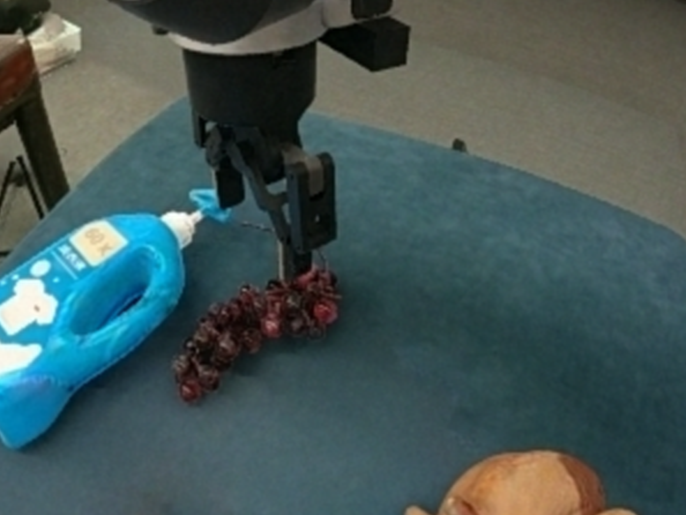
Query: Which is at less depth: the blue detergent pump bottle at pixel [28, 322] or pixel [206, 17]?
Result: Pixel [206, 17].
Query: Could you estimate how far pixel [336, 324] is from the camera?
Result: Estimated at 48.5 cm.
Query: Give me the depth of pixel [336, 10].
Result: 28.4 cm from the camera.
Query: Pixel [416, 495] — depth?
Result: About 37.8 cm from the camera.
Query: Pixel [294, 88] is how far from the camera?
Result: Looks like 30.2 cm.
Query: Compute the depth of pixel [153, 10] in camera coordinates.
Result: Approximately 14.2 cm.
